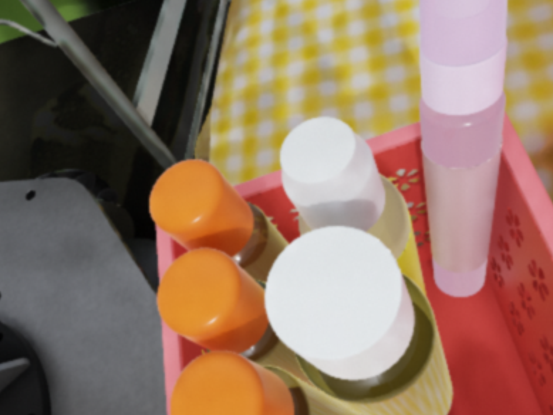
Prompt: What distance separates the spot at pixel column 189, row 293 from the camera, in cm? A rough figure will do. Answer in JSON.
Response: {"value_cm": 12}

Prompt: how far away is the spot at pixel column 548, row 61 from the spot at pixel column 536, row 0
Report lengths in cm. A rough figure will do. Answer in JSON.
Response: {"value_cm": 4}

Prompt: Which sits further from the lens, the spot at pixel column 542, row 134 or the spot at pixel column 113, row 363? Answer in JSON.
Response: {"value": "spot at pixel column 113, row 363"}

